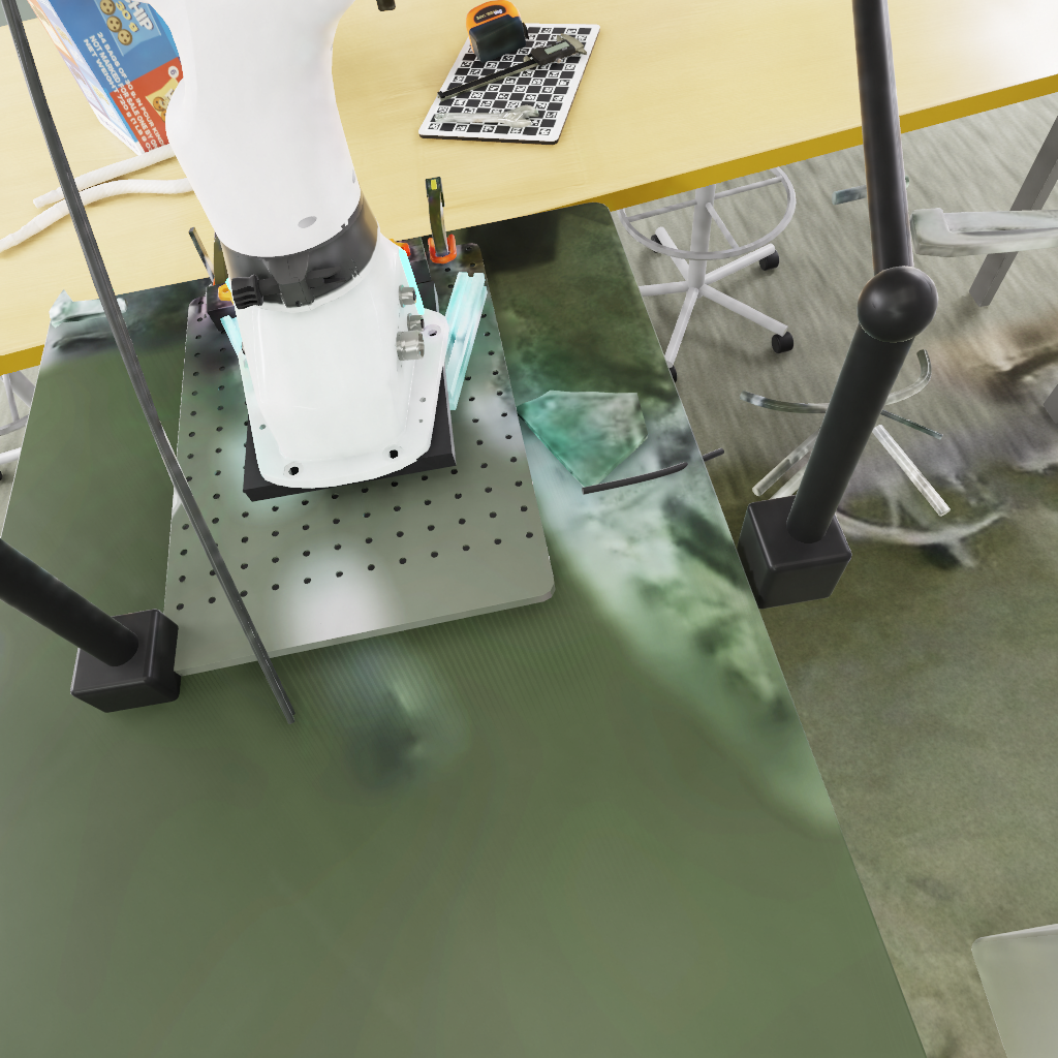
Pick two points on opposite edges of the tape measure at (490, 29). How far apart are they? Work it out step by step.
Actual span: about 8.2 cm
Endpoints: (469, 38), (520, 18)
Apparent span = sqrt((520 - 469)^2 + (38 - 18)^2) = 55 px
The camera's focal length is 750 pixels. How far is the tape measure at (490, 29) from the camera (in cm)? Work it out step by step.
Distance = focal length * actual span / apparent span = 750 * 8.2 / 55 = 111.8 cm
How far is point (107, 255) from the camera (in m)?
1.011
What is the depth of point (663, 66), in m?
1.102
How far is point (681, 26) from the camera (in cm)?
115.2
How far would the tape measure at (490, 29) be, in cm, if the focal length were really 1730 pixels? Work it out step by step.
Distance = focal length * actual span / apparent span = 1730 * 8.2 / 55 = 257.9 cm
